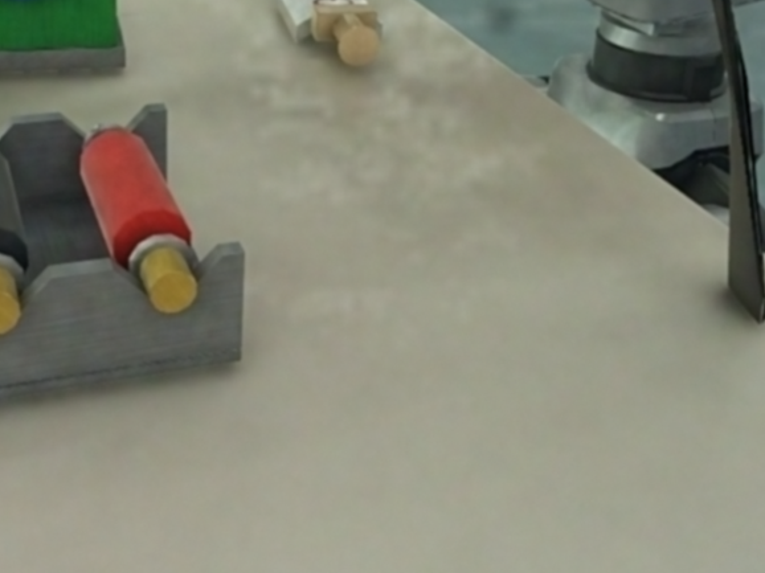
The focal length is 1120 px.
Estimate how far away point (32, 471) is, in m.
0.317
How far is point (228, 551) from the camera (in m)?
0.294
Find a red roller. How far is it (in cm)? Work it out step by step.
Pixel: (139, 201)
Edges: (104, 236), (174, 199)
Size in the image = √((174 − 104)² + (236 − 199)²) = 79 px
True size ≈ 2.6 cm
Distance from the camera = focal length × true size / size in the image = 1120 × 2.6 / 79 = 36.9 cm
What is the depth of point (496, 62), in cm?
62.1
